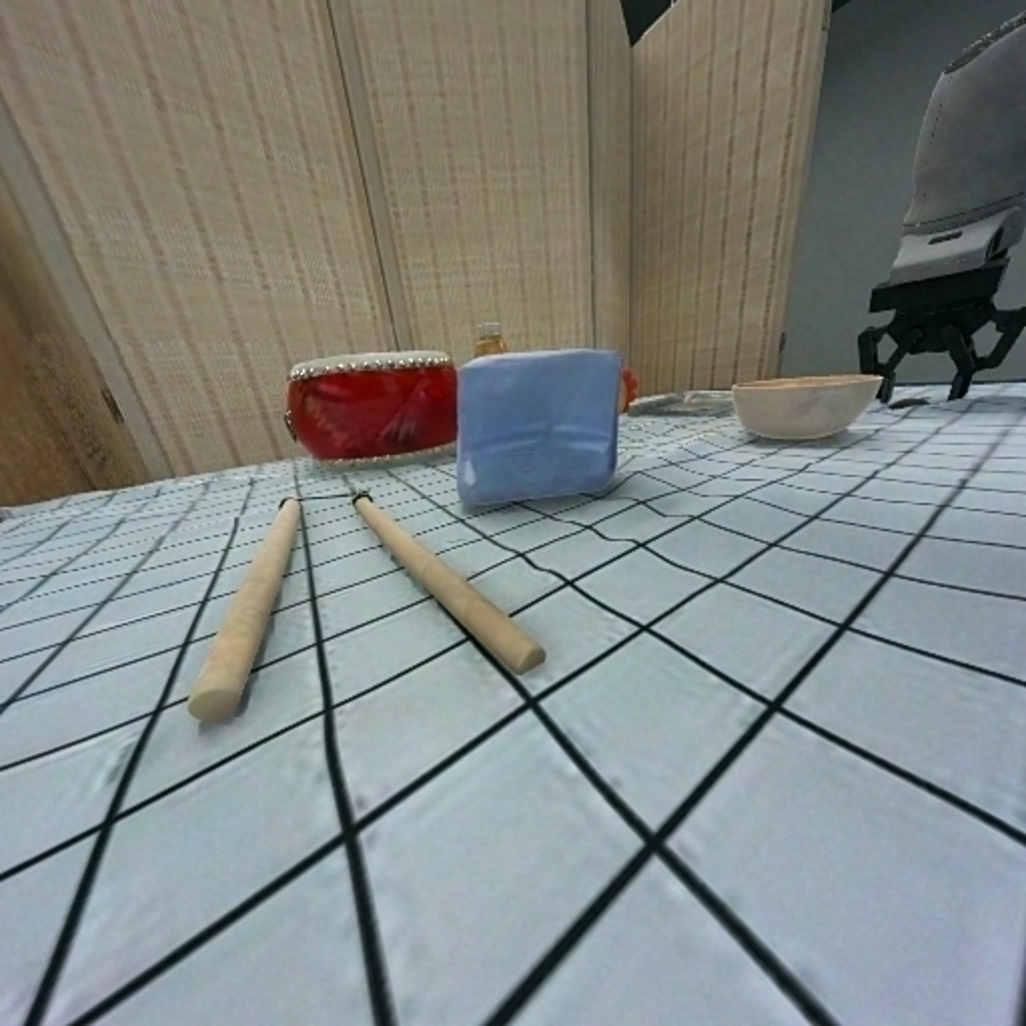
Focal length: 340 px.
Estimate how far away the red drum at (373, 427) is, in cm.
37.8
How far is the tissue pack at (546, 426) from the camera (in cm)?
23.2
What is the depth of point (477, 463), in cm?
23.6
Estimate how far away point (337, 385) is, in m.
0.376
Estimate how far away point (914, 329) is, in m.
0.424
